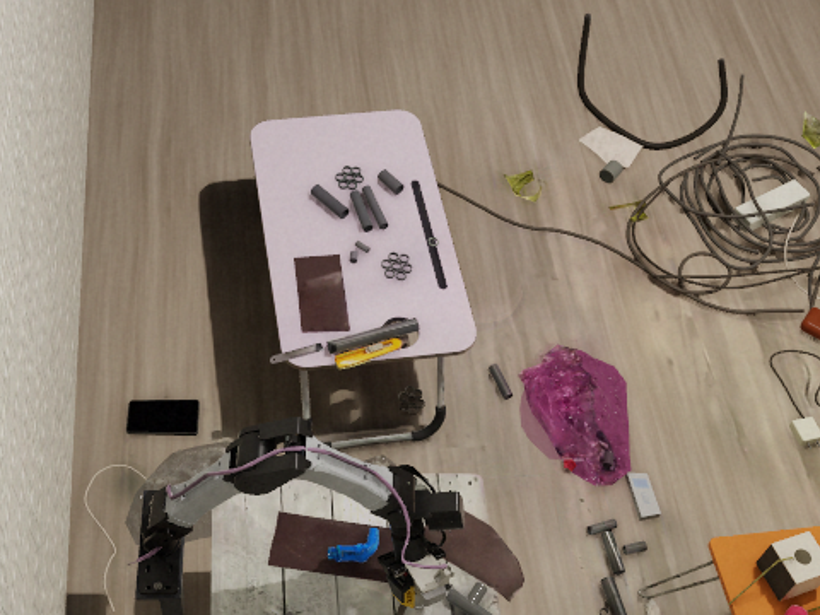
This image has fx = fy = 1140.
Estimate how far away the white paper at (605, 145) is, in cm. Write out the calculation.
True size ≈ 14.9 cm
Edge pixels: (585, 135), (633, 159)
Apparent size = √((633 − 585)² + (159 − 135)²) = 54 px
Distance = focal length × true size / apparent size = 1140 × 14.9 / 54 = 314.6 cm
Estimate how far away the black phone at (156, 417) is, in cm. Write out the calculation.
True size ≈ 16.6 cm
Edge pixels: (126, 417), (199, 417)
Apparent size = 199 − 126 = 73 px
Distance = focal length × true size / apparent size = 1140 × 16.6 / 73 = 259.2 cm
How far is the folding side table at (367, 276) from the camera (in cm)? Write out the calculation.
True size ≈ 42.2 cm
Edge pixels: (271, 291), (459, 263)
Apparent size = √((459 − 271)² + (291 − 263)²) = 190 px
Distance = focal length × true size / apparent size = 1140 × 42.2 / 190 = 253.2 cm
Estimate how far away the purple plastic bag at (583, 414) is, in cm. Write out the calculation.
True size ≈ 24.3 cm
Edge pixels: (521, 418), (626, 412)
Apparent size = √((626 − 521)² + (418 − 412)²) = 105 px
Distance = focal length × true size / apparent size = 1140 × 24.3 / 105 = 263.8 cm
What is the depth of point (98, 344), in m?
2.716
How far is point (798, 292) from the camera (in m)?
2.855
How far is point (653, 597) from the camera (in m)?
2.340
